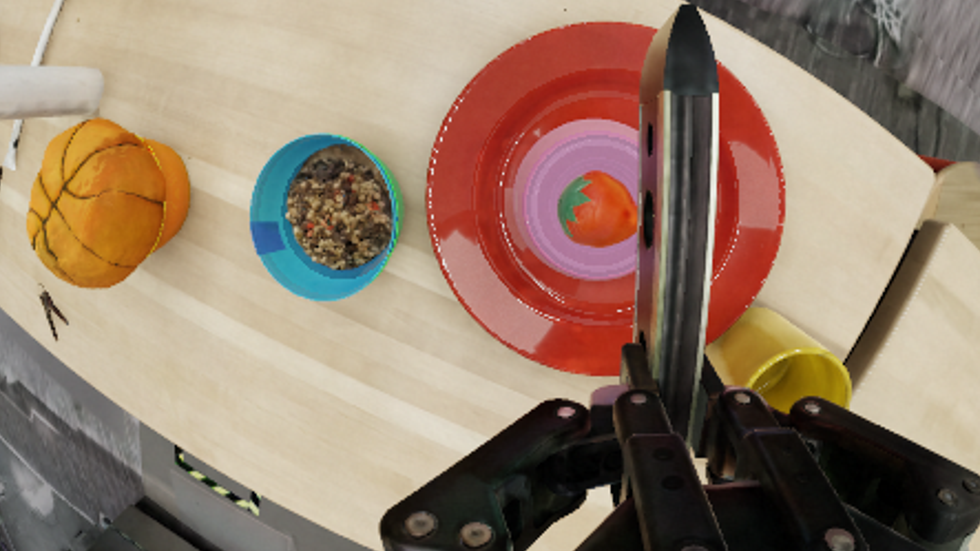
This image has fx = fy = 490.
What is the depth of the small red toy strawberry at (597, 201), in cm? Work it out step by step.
Physical size ≈ 4.3 cm
Edges: (597, 170), (597, 247)
Size in pixels = 247 − 170 = 77 px
Depth = focal length × physical size ÷ size in pixels = 490 × 4.3 ÷ 77 = 27.4 cm
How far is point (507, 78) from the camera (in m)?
0.306
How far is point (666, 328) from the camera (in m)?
0.132
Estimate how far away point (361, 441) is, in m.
0.435
